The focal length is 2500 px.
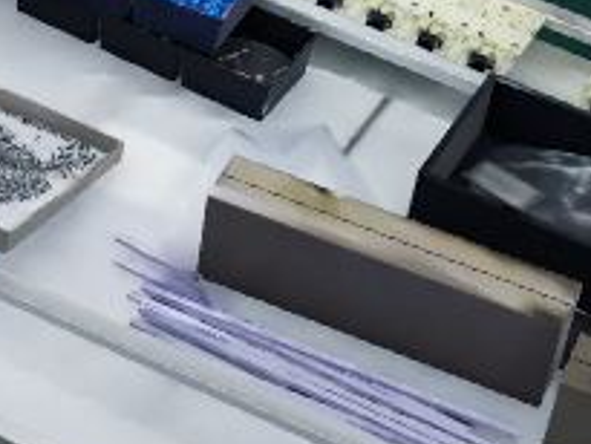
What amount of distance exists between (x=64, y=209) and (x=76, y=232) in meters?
0.038

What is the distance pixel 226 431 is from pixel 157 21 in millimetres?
558

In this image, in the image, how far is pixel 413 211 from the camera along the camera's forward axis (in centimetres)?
272.3

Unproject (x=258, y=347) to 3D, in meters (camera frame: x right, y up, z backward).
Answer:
(-0.039, -0.130, -2.590)

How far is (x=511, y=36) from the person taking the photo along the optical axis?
9.633 feet

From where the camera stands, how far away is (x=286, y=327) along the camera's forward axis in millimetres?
2617

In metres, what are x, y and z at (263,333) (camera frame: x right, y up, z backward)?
(-0.033, -0.115, -2.586)

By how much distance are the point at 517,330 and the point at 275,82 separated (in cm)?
46.8

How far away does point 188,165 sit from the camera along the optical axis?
2.782 metres

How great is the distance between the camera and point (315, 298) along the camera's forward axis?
2604 millimetres

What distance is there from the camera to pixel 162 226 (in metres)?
2.704

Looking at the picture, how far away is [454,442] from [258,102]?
515 millimetres

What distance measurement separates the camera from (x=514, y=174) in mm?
2794

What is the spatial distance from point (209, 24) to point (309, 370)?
0.451 m

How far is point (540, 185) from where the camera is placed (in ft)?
9.128

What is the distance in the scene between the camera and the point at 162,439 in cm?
247.8

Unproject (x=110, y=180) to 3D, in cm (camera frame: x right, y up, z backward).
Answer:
(-20.3, 4.6, -274.7)

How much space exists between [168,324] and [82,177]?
200 millimetres
